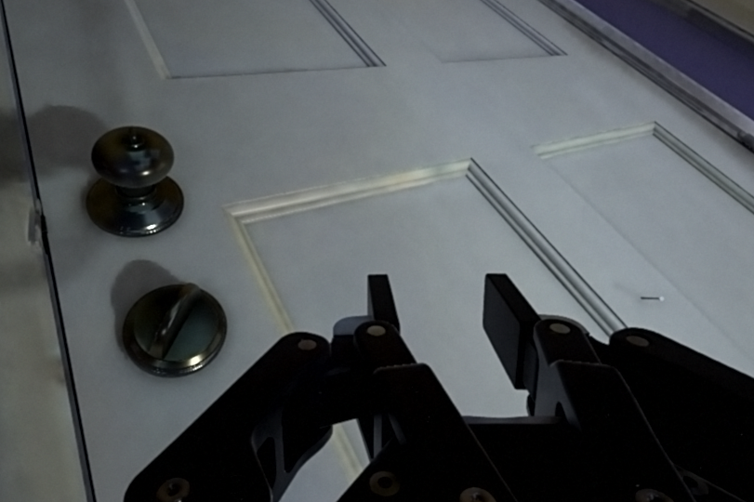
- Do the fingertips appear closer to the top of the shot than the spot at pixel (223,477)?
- Yes.
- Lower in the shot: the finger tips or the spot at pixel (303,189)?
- The finger tips are lower in the shot.
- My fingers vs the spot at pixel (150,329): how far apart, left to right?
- That's 14.7cm left.
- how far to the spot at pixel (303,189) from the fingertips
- Estimated at 25.9cm.
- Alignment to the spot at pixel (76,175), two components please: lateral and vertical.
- The move is 23.6cm left and 0.5cm up.
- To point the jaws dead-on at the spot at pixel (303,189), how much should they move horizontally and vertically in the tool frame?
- Move the gripper 6.5cm left and 1.7cm down.
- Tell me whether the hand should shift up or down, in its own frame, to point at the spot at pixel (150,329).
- It's down in the gripper's frame.
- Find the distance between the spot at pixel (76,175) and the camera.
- Approximately 36.4cm.
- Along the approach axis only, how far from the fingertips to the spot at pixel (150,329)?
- 9.7cm from the fingertips.
